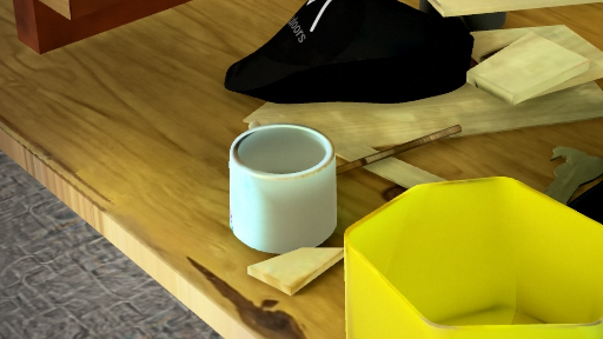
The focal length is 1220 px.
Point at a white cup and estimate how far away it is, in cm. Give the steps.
Location: (283, 175)
Edge pixels: (229, 188), (336, 188)
Size in the image = 336 - 229 = 107 px
True size ≈ 9.6 cm
Distance = focal length · true size / size in the image = 1220 · 9.6 / 107 = 109.5 cm
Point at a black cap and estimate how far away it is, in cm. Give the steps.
Location: (372, 47)
Edge pixels: (253, 51), (472, 51)
Size in the image = 472 - 253 = 219 px
True size ≈ 23.9 cm
Distance = focal length · true size / size in the image = 1220 · 23.9 / 219 = 133.1 cm
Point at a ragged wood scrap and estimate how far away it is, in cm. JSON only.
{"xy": [576, 164], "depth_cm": 122.2}
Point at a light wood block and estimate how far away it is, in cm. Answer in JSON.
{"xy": [503, 72], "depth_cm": 133.6}
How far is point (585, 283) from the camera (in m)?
0.96
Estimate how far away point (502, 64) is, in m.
1.35
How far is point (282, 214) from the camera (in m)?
1.08
